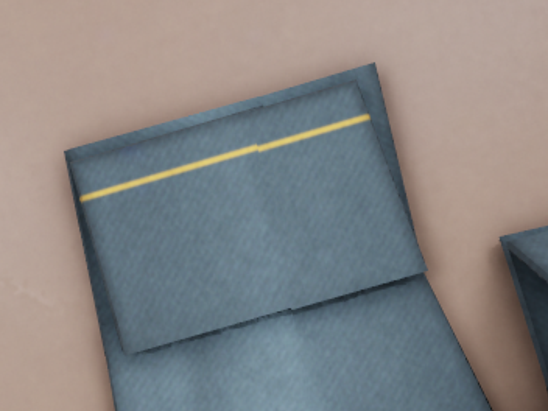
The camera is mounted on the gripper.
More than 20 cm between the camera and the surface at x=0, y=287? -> yes
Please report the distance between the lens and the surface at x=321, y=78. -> 30.0 cm
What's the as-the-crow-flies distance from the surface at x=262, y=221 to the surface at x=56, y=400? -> 11.3 cm
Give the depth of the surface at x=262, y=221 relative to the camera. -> 28.1 cm
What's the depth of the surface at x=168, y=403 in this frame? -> 27.0 cm
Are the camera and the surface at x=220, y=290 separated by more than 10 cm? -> yes
